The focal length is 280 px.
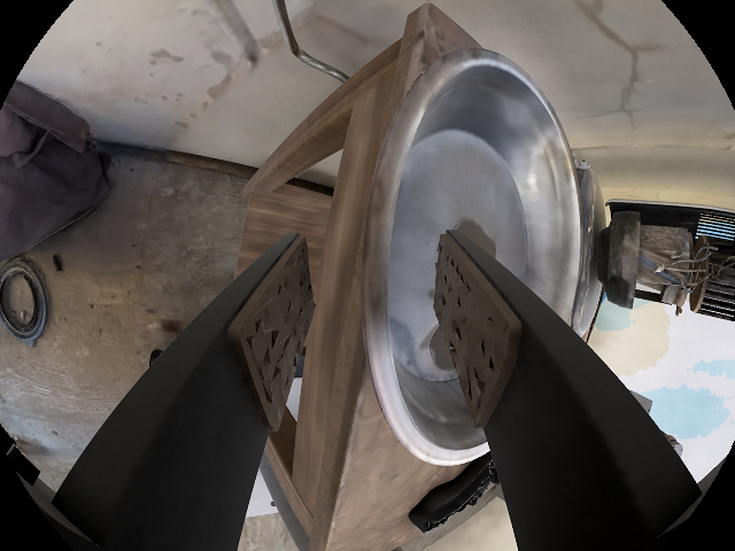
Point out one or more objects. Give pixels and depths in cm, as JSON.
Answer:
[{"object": "bent grey-brown strand", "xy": [299, 54], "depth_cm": 18.0}, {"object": "black cloth", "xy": [469, 491], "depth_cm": 16.6}]

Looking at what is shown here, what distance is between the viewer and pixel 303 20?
0.580 ft

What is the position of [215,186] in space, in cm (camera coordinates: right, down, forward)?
(-43.5, -25.5, 68.4)

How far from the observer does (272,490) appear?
427 mm

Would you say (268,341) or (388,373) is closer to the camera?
(268,341)

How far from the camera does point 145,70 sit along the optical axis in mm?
217

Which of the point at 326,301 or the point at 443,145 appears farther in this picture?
the point at 326,301

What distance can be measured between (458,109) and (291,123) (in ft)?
1.328

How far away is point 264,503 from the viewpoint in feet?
1.854

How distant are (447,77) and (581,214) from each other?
0.153 meters

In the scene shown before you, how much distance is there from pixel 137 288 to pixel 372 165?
31.24 inches

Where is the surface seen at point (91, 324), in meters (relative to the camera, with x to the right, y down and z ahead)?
(-0.794, 0.140, 0.506)

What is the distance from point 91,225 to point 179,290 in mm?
342

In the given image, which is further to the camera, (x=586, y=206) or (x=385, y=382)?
(x=586, y=206)

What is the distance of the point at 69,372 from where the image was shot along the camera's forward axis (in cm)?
45.3

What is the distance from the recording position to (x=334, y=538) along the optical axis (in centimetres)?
11.6

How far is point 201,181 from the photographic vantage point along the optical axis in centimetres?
65.9

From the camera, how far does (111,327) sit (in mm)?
548
